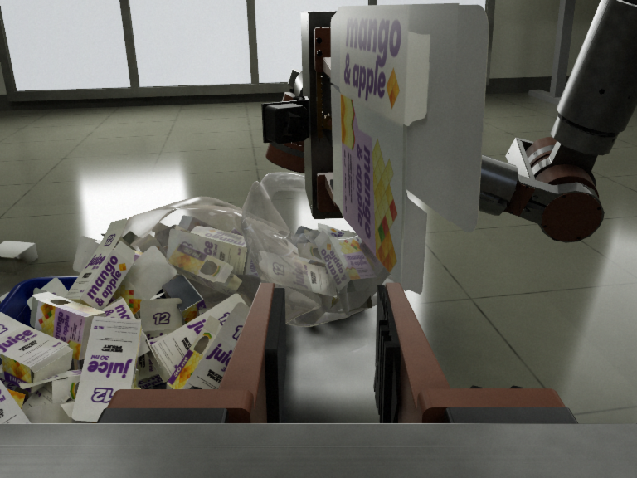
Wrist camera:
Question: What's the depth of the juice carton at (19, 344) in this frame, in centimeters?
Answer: 86.3 centimeters

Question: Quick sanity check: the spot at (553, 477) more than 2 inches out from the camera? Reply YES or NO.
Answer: YES

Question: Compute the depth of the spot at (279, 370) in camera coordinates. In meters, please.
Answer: 0.151 meters

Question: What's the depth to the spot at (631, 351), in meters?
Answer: 1.086 meters

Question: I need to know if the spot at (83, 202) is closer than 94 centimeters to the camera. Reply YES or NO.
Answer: NO

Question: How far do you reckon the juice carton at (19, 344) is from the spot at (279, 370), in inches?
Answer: 32.7 inches

